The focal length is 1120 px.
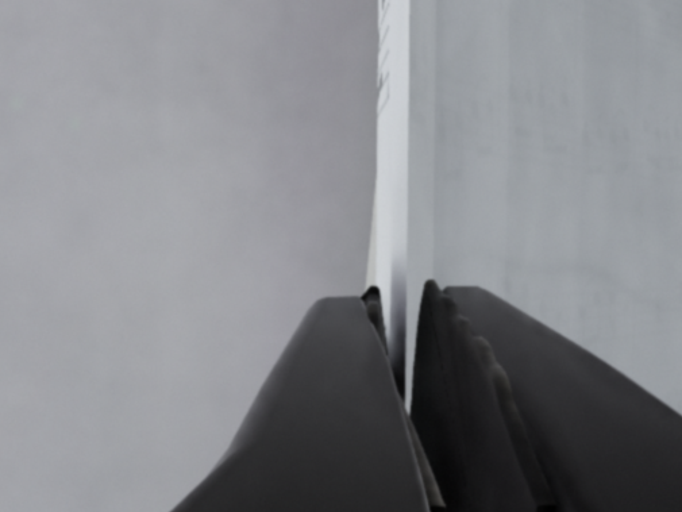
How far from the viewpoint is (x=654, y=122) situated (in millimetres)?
176

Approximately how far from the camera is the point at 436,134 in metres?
0.116

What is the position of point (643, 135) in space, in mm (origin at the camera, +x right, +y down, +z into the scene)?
(46, -18, 173)

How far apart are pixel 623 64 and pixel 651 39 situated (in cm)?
1.1

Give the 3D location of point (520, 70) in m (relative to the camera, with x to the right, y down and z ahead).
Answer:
(0.022, -0.022, 0.139)

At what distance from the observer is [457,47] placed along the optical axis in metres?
0.121

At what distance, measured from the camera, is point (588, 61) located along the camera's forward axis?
0.157 metres

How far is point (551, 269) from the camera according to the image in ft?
0.486

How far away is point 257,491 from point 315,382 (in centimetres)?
1.4

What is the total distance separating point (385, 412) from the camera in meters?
0.050

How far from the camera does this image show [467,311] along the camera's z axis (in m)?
0.067

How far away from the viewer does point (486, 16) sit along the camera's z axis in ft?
0.423

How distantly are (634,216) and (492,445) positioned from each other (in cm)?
12.5

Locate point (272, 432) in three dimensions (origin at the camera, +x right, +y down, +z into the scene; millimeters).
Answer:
(-3, 7, 46)

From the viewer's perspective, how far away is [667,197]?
18.1 centimetres
